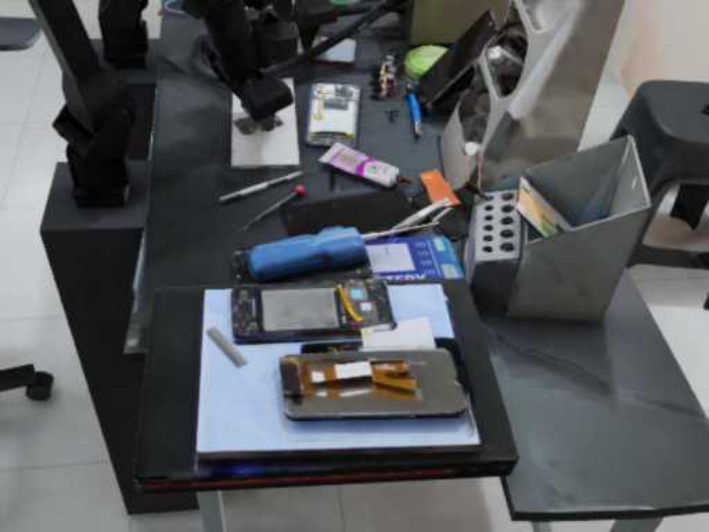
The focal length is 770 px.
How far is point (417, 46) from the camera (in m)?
1.32
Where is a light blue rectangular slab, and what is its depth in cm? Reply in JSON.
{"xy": [243, 401], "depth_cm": 72.8}
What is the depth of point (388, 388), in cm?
72.9
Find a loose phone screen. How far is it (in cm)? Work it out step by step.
Pixel: (409, 381)
Edge pixels: (281, 388), (461, 382)
Span in the image = sqrt((461 - 281)^2 + (388 - 382)^2) = 180 px
Real span ≈ 17.1 cm
Depth = focal length * real span / span in the image = 770 * 17.1 / 180 = 73.2 cm
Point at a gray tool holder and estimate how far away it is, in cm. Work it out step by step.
Pixel: (607, 173)
Edge pixels: (470, 219), (640, 230)
Span in the image = sqrt((640 - 470)^2 + (230 - 219)^2) = 170 px
Real span ≈ 19.3 cm
Depth = focal length * real span / span in the image = 770 * 19.3 / 170 = 87.4 cm
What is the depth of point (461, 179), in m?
1.02
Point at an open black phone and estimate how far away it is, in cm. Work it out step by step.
Pixel: (369, 308)
Edge pixels: (231, 313), (390, 305)
Span in the image = sqrt((390 - 231)^2 + (313 - 305)^2) = 159 px
Real span ≈ 16.5 cm
Depth = focal length * real span / span in the image = 770 * 16.5 / 159 = 79.9 cm
